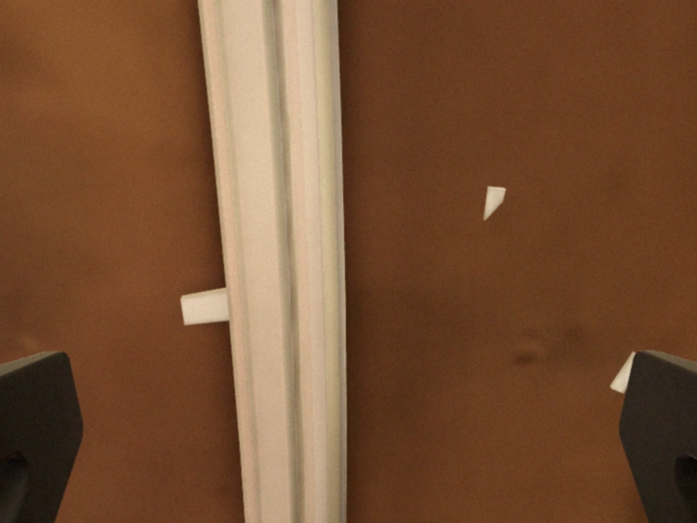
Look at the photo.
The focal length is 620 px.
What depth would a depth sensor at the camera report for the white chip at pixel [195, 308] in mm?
About 136 mm
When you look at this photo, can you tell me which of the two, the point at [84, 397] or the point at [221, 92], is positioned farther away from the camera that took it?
The point at [84, 397]
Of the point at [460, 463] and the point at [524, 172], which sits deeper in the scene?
The point at [460, 463]
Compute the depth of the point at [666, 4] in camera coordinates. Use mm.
About 121 mm
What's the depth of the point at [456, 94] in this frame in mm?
About 125 mm
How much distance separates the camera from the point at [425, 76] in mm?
About 123 mm
